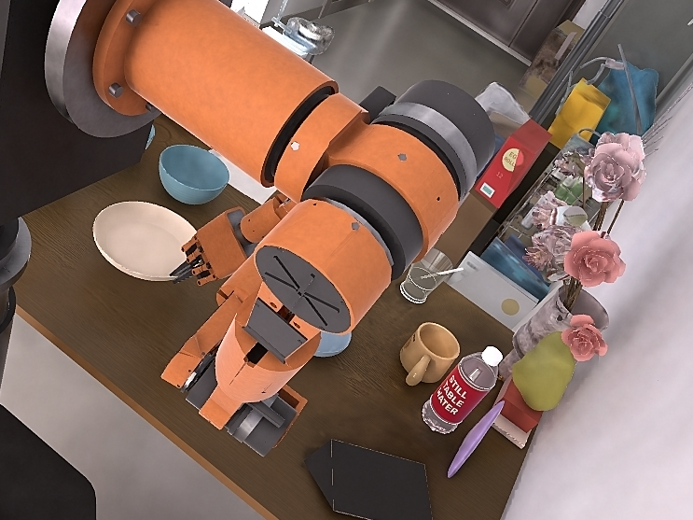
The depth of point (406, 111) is 17.5 in.
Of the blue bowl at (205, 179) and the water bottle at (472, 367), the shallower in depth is the water bottle.
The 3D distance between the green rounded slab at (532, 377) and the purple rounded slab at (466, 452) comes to 7.9 in.
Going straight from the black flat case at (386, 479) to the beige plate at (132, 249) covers 22.4 in.
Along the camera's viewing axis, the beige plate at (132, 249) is 47.6 in out.
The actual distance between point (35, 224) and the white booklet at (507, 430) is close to 36.8 in.
